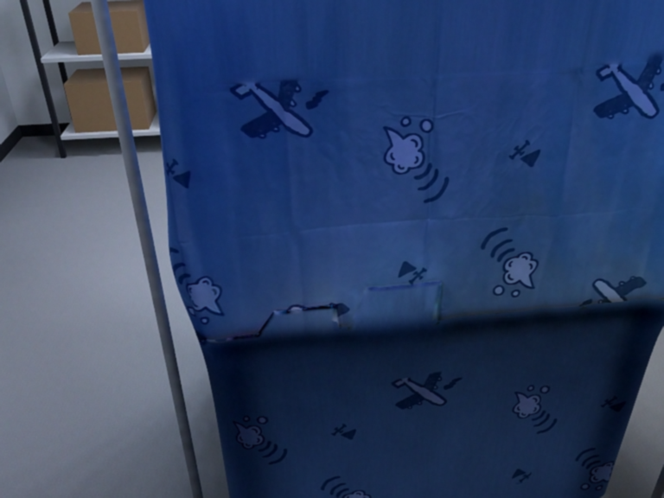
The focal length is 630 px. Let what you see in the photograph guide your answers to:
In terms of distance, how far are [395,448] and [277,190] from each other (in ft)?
2.46

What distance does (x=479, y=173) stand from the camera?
115.5 centimetres

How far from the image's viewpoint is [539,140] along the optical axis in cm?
113.1

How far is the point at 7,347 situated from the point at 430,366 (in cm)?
177.4

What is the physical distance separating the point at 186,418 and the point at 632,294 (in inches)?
38.88

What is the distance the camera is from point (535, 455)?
5.295 feet

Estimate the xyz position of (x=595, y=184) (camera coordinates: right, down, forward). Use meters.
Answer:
(0.501, -0.123, 1.200)

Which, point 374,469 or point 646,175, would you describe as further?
point 374,469

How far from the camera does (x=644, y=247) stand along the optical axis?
130.2 cm

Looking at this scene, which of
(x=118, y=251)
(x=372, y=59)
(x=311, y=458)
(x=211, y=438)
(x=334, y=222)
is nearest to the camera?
(x=372, y=59)

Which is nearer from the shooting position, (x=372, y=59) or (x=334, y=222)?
(x=372, y=59)

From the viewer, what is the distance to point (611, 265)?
1.31 meters

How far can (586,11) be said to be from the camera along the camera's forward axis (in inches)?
40.12

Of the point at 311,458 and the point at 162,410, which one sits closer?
the point at 311,458

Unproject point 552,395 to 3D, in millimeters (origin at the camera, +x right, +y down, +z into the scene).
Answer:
(527, 350, 1505)

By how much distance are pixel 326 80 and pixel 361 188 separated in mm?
212

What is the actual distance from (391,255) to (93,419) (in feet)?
4.47

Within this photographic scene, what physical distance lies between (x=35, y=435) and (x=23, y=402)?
175mm

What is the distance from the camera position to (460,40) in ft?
3.34

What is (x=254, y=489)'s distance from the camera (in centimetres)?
154.7

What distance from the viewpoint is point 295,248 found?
3.936ft

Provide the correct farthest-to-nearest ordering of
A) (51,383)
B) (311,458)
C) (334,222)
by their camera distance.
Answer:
(51,383) → (311,458) → (334,222)

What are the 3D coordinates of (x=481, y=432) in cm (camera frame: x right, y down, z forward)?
(36.5, 44.9, 154.2)
